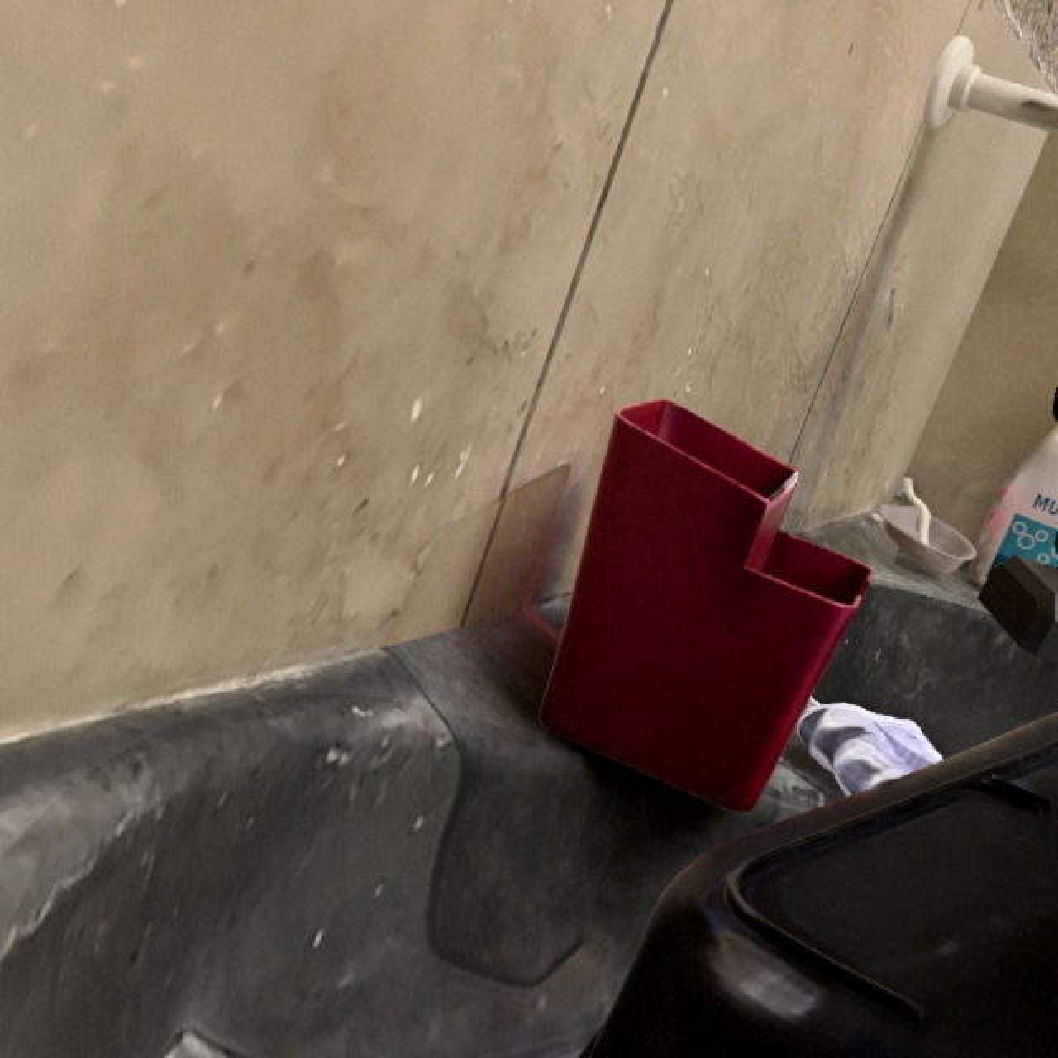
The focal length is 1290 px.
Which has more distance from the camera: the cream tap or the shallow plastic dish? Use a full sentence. Of the shallow plastic dish and the cream tap, the one sitting further away is the shallow plastic dish.
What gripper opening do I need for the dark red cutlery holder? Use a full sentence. Width-wise, the dark red cutlery holder comes in at 9.7 centimetres.
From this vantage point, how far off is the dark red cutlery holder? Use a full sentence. From the lens, the dark red cutlery holder is about 46.4 centimetres away.
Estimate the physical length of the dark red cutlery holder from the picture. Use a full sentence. In the real world, the longest dimension of the dark red cutlery holder is about 14.1 centimetres.
